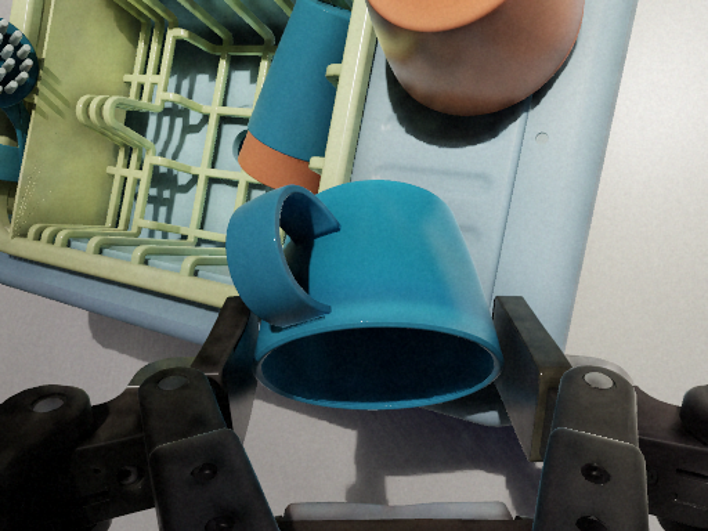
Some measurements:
Q1. I need to know: is the blue toy cup near (401, 296) nearer the camera than the yellow green dish rack near (87, 94) is?
A1. yes

Q2. Which is closest to the camera between the spot at pixel (40, 46) and the spot at pixel (162, 346)?
A2. the spot at pixel (40, 46)

Q3. the depth at the spot at pixel (119, 64)?
A3. ~27.2 cm

Q4. Please compute the straight-line distance between the yellow green dish rack near (87, 94) and the spot at pixel (42, 374).
A4. ~21.3 cm

Q5. In this picture, how far from the camera is the spot at pixel (407, 159)?
A5. ~17.3 cm

Q6. From the camera's point of view, is the spot at pixel (42, 374) or the spot at pixel (495, 238) farther away?
A6. the spot at pixel (42, 374)

